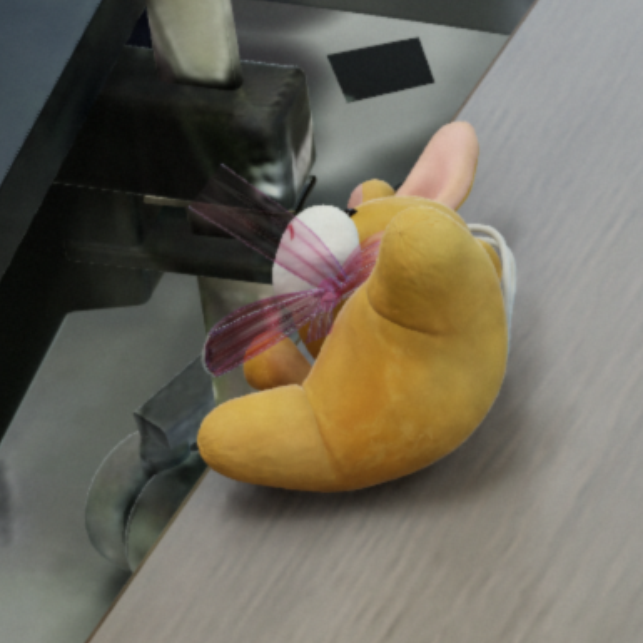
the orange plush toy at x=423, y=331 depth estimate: 0.69 metres
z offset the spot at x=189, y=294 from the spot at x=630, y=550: 1.28 metres
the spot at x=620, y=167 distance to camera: 0.78 metres
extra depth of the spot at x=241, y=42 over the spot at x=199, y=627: 1.46 metres
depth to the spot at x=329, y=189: 2.03 metres
